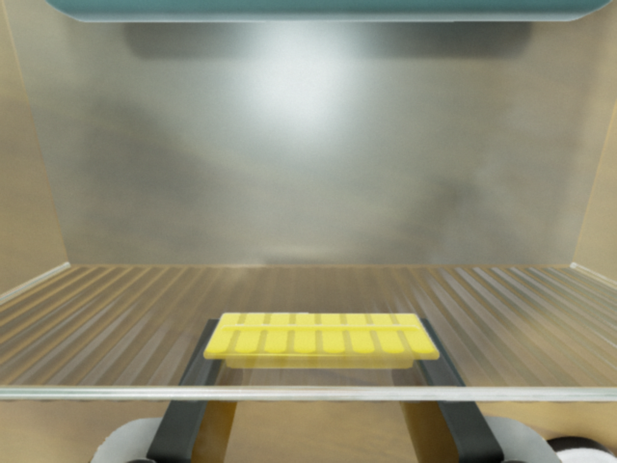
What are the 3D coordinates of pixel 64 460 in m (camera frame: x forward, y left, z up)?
(0.166, 0.134, -0.125)

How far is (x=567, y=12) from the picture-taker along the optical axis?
0.245ft

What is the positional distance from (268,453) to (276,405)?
33 mm

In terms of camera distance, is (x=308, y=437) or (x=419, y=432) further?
(x=308, y=437)

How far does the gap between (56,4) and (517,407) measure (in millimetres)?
234

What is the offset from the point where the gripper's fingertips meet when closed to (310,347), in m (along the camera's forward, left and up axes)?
(-0.026, 0.002, 0.009)

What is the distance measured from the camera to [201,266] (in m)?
0.132

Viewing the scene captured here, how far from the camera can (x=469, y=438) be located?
0.054 meters

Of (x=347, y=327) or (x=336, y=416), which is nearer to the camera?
(x=347, y=327)

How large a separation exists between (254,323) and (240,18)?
0.255 feet

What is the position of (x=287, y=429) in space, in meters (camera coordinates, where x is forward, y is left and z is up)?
(0.159, 0.011, -0.104)

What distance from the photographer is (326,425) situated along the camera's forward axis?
0.158 meters

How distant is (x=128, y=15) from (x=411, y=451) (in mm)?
218

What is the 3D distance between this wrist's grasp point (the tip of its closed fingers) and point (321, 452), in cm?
11.1

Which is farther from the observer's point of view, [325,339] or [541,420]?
[541,420]

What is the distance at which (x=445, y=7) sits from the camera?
73 millimetres

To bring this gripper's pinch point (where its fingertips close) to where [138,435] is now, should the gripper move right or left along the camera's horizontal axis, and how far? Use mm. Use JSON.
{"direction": "left", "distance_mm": 35}

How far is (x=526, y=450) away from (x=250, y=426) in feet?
0.458

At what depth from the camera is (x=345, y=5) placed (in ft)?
0.237

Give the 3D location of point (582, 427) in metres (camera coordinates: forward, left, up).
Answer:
(0.158, -0.143, -0.102)

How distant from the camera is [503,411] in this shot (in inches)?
6.10

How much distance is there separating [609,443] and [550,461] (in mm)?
174

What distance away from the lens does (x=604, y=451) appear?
6.05 inches

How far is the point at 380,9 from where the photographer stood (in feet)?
0.241

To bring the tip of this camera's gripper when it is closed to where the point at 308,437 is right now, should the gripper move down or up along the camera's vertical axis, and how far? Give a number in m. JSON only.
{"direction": "down", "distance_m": 0.075}
